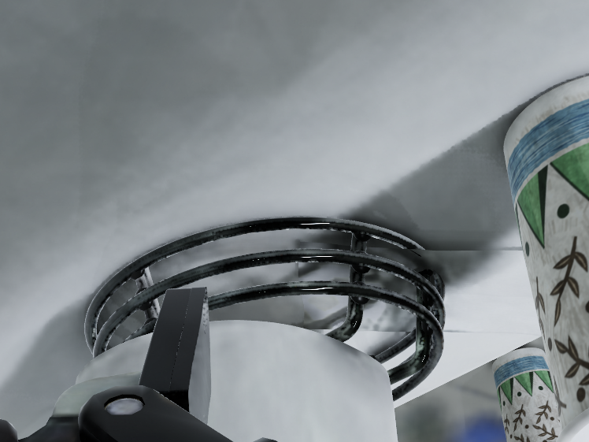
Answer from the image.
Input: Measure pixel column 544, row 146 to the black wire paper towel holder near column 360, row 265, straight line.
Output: 8.9 cm
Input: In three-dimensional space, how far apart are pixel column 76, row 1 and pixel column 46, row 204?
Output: Around 9.6 cm, point to point.
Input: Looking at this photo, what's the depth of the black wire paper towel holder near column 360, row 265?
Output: It's 34.5 cm away.
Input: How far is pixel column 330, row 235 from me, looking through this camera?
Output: About 35.9 cm.
